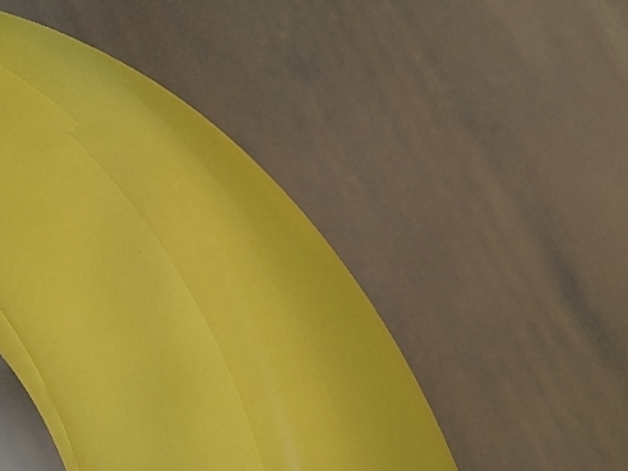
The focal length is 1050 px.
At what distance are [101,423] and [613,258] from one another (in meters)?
0.16

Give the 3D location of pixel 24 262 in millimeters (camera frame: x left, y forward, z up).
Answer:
(27, 97, -2)

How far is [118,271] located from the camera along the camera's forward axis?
0.306 ft

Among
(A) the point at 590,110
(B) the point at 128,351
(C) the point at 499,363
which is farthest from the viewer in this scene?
(A) the point at 590,110

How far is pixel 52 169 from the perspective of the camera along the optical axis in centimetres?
9.9

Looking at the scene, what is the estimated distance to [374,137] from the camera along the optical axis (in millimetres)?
229

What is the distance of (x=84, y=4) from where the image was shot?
23.1 cm

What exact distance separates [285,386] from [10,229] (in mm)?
32

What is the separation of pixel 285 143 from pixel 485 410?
0.07 meters

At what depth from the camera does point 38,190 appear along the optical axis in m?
0.10

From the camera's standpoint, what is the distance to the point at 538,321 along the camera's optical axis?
8.64 inches

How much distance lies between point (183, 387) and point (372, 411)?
0.02 m

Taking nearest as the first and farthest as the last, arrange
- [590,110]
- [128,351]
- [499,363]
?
1. [128,351]
2. [499,363]
3. [590,110]

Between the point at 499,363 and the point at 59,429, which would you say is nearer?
the point at 59,429

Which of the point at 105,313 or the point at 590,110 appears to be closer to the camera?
the point at 105,313

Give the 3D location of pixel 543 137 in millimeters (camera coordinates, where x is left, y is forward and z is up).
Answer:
(-51, 233, 22)

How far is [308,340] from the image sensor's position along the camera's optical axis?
88 millimetres

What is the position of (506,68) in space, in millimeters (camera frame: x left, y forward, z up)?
(-43, 238, 38)

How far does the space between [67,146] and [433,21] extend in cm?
15.4

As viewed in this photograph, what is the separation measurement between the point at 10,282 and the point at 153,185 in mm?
16

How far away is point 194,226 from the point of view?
0.09 metres

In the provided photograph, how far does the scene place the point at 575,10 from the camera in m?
0.24

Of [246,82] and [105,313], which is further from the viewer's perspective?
[246,82]
